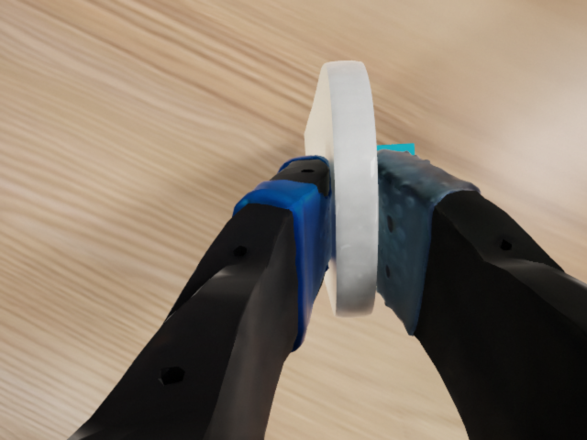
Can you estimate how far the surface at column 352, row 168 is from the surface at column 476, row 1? around 186mm
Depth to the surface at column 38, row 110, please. around 259mm
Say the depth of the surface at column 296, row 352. around 257mm
